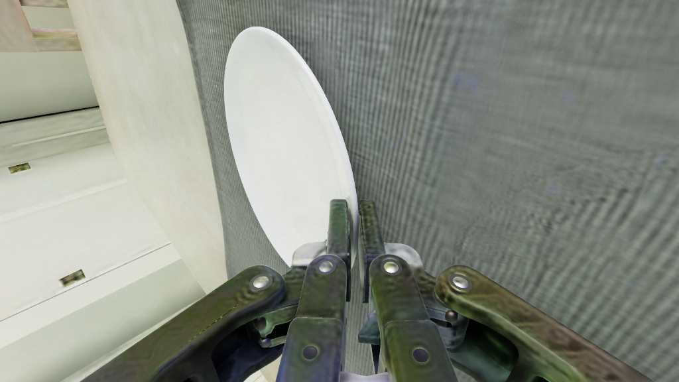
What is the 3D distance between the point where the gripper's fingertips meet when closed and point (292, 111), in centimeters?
5.8

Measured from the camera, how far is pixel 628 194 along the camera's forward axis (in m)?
0.09

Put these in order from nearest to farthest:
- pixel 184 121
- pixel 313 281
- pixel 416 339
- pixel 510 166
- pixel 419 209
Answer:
pixel 416 339, pixel 313 281, pixel 510 166, pixel 419 209, pixel 184 121

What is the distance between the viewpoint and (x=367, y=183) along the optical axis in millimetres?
159

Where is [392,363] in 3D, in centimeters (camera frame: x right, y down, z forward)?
(1.1, 3.5, 6.4)

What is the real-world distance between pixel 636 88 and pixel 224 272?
1.356 feet

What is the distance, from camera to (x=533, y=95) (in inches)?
3.74

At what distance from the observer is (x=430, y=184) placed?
0.13 m

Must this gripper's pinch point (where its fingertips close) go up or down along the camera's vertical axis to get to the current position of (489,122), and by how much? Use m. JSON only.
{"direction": "up", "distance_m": 0.035}

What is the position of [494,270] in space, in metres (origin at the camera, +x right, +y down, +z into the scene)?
(0.062, 0.032, 0.126)

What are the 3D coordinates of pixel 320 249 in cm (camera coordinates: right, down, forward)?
(-0.6, 2.0, 10.8)

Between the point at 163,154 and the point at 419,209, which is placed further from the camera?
the point at 163,154

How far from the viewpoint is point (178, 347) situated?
0.07 meters

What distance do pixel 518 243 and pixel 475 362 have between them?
0.05 meters

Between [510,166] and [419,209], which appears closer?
[510,166]

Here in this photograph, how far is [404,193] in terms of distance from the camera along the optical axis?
0.462 feet

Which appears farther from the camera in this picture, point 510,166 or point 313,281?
point 510,166

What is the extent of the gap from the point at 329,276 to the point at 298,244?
0.11m

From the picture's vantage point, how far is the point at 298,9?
14.9cm

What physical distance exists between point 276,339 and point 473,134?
93mm

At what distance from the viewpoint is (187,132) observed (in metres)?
0.31

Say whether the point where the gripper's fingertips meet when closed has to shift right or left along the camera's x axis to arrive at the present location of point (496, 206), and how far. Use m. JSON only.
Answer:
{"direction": "right", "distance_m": 0.052}

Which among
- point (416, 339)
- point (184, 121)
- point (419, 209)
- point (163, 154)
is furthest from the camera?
point (163, 154)

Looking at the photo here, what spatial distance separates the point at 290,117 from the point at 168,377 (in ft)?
0.38

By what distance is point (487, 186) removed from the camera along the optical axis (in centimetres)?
11.5

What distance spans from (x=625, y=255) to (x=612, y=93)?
4.8 cm

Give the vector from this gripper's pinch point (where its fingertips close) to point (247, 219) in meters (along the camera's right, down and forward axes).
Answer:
(-0.087, 0.013, 0.143)
